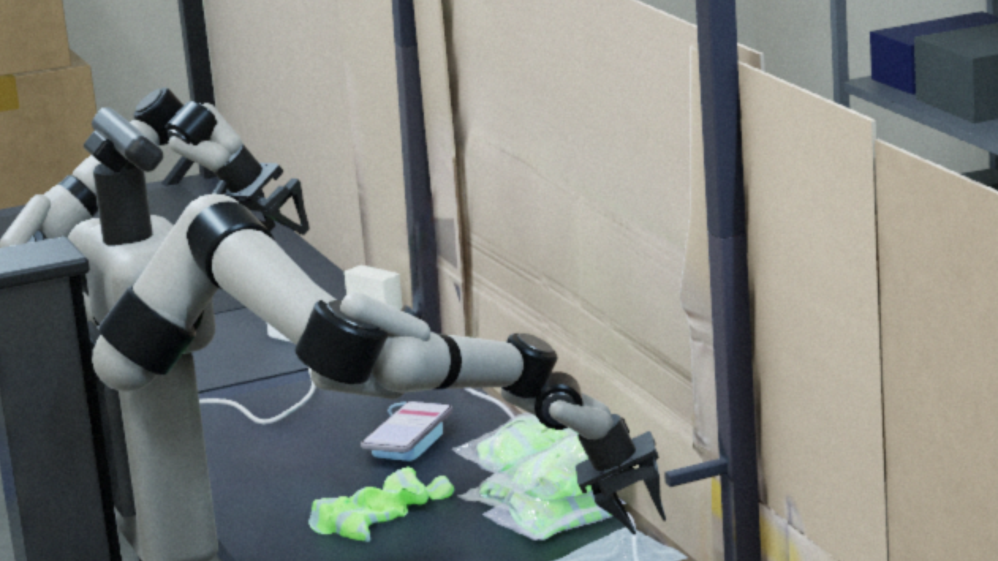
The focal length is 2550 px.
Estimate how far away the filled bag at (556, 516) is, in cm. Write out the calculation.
True size ≈ 15.7 cm
Edge pixels: (485, 512), (603, 519)
Apparent size = √((603 - 485)² + (519 - 512)²) = 118 px
Depth = focal length × true size / apparent size = 2550 × 15.7 / 118 = 339.3 cm
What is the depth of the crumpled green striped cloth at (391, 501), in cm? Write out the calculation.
True size ≈ 20.1 cm
Edge pixels: (314, 530), (448, 481)
Apparent size = √((448 - 314)² + (530 - 481)²) = 143 px
Depth = focal length × true size / apparent size = 2550 × 20.1 / 143 = 358.4 cm
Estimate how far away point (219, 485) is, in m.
3.573
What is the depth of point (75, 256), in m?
3.014
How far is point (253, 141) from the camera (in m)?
4.841
